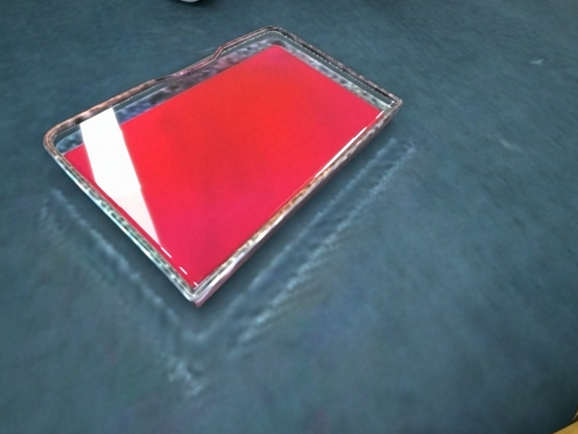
distance from camera to the flat red case at pixel 206,131?
a. 38.3 cm b. 26.2 cm c. 18.0 cm d. 12.4 cm
d
From the camera's viewpoint, is point 89,392 closer in than point 222,16?
a. Yes b. No
a
Please determine whether point 547,118 is closer to the camera than point 20,222.
a. No b. Yes
a
